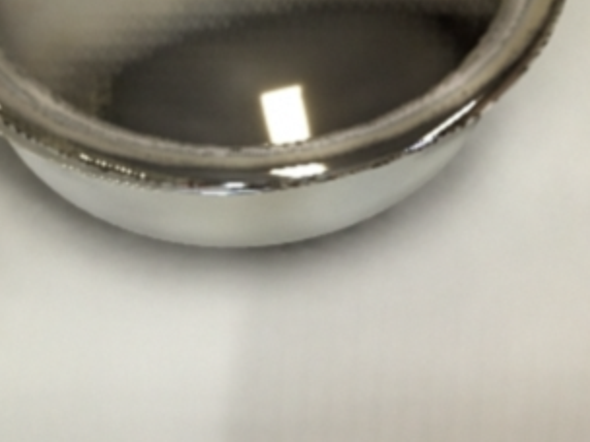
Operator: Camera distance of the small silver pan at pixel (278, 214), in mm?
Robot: About 108mm.
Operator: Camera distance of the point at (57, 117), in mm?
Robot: About 98mm.
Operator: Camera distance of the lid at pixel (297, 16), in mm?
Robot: About 105mm.
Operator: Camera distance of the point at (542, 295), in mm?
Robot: About 117mm.
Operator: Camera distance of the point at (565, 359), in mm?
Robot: About 112mm.
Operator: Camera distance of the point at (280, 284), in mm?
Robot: About 118mm.
